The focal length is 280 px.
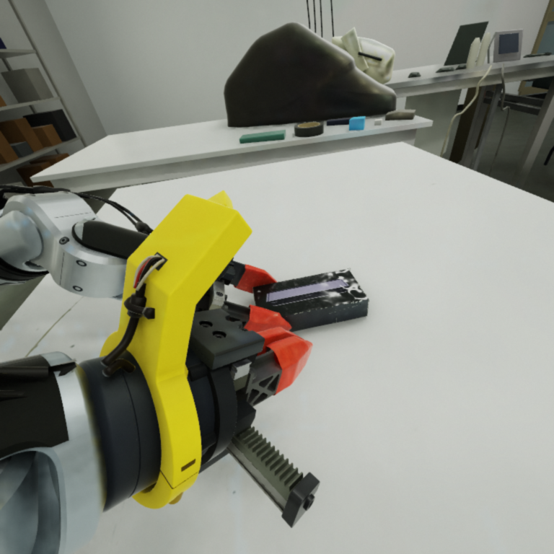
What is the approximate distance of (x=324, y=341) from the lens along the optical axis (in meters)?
0.27

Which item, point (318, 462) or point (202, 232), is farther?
point (318, 462)

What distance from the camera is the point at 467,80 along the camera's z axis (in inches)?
53.72

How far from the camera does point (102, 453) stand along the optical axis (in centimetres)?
7.9

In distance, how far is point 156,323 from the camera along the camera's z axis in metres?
0.09

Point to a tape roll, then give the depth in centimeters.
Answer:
(305, 130), 81.4 centimeters

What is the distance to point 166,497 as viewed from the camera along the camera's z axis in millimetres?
89

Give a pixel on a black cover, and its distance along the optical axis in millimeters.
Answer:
(332, 83), 886 millimeters

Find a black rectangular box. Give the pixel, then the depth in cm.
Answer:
(312,309), 26.9 cm

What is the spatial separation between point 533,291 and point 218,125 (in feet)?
3.91

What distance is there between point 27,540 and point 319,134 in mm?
922

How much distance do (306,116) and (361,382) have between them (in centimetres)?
98.9

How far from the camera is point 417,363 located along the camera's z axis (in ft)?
0.79

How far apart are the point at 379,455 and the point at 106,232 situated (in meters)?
0.26

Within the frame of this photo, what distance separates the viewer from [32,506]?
7.7cm

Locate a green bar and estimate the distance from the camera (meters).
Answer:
(272, 135), 0.825 meters

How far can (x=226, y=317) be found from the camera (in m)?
0.14

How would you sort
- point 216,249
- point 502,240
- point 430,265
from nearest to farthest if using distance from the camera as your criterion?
point 216,249
point 430,265
point 502,240

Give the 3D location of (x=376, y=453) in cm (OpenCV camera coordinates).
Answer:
(6.9, 12.2, 19.1)

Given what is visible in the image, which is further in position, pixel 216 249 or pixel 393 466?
pixel 393 466

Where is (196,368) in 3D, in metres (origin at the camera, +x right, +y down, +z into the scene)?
(-0.031, 0.035, 0.106)
